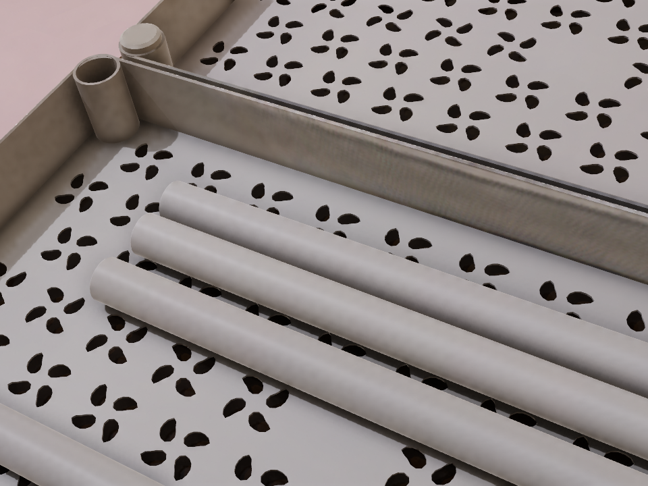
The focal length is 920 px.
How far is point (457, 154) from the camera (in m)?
0.307
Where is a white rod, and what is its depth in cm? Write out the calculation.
Position in the image: (39, 464)
Endpoints: (22, 476), (47, 427)
Apparent span = √((47 − 22)² + (476 − 427)²) = 55 px
Actual span ≈ 1.6 cm
Distance = focal length × actual span ÷ apparent span = 920 × 1.6 ÷ 55 = 26.8 cm
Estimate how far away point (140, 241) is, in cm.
32.6
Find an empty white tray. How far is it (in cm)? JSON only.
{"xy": [147, 44], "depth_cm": 36.5}
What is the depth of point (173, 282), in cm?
31.1
